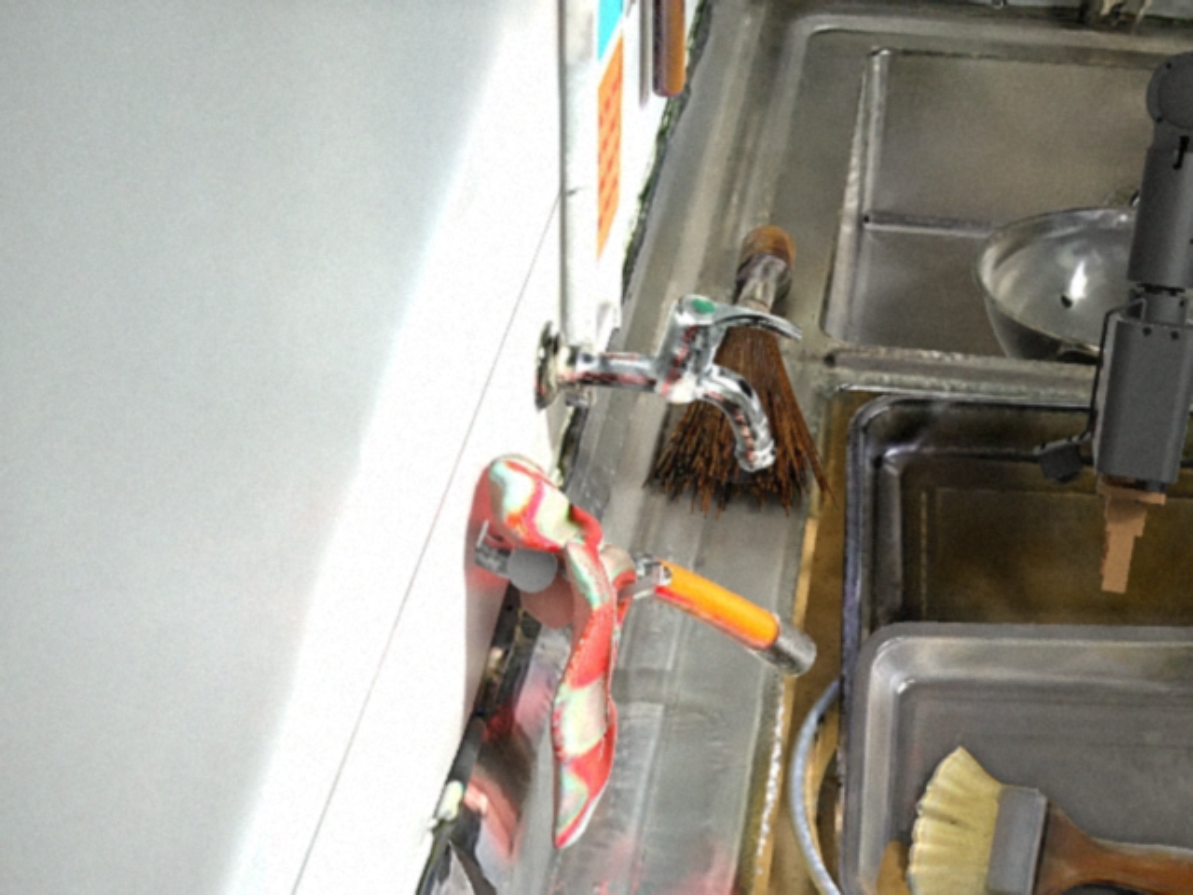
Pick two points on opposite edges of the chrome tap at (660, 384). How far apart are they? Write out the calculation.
True size: about 12.2 cm
Endpoints: (536, 349), (766, 415)
Size in pixels = sqrt((766 - 536)^2 + (415 - 349)^2) = 239 px
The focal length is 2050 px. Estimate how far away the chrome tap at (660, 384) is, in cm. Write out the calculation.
Distance = focal length * true size / size in pixels = 2050 * 12.2 / 239 = 104.6 cm
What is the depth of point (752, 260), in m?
1.467
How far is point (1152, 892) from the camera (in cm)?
115.2
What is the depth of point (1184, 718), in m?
1.227
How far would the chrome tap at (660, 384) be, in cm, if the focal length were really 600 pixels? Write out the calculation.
Distance = focal length * true size / size in pixels = 600 * 12.2 / 239 = 30.6 cm
